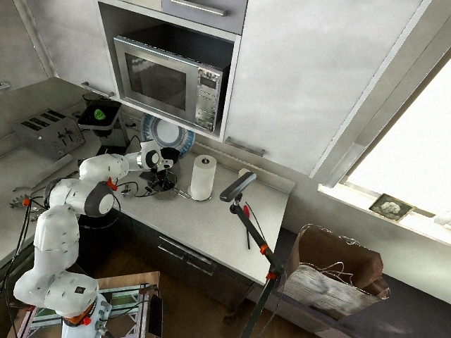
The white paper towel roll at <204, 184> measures 0.12 m across.
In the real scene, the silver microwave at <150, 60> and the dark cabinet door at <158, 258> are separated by 1.33 m, point to point.
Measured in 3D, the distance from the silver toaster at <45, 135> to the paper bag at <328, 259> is 1.90 m.
